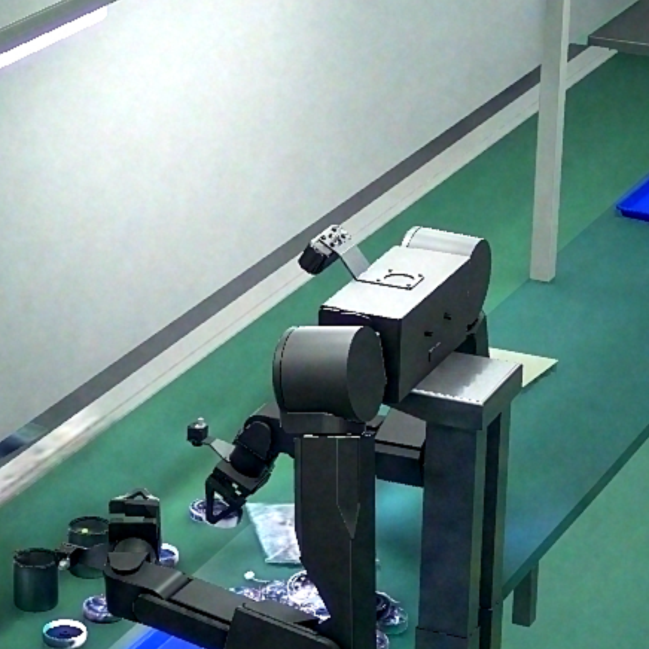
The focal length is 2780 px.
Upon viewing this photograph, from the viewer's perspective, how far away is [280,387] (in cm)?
345.7

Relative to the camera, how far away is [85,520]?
4.262 m

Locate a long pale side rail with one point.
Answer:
(262, 293)

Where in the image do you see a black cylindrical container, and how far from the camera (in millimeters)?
(32, 584), 4106 millimeters

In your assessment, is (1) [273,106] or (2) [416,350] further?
(1) [273,106]

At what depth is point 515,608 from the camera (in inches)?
226.90

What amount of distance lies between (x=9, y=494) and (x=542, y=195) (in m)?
1.423

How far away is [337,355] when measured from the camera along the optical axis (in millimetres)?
3428

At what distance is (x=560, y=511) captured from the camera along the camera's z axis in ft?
14.930

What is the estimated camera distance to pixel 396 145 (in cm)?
470.9

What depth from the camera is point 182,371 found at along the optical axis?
5.014 meters

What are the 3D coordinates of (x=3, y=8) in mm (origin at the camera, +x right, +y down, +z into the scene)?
(-337, -332, 2924)

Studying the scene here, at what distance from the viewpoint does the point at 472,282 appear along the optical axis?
3.803m

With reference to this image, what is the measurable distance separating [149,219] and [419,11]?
98.5 centimetres

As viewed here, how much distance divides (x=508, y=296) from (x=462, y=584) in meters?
1.796

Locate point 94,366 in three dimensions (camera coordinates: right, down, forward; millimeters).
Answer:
(-314, 58, 3807)

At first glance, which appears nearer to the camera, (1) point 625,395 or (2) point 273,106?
(2) point 273,106

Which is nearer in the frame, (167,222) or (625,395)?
(167,222)

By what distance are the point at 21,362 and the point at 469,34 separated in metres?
1.588
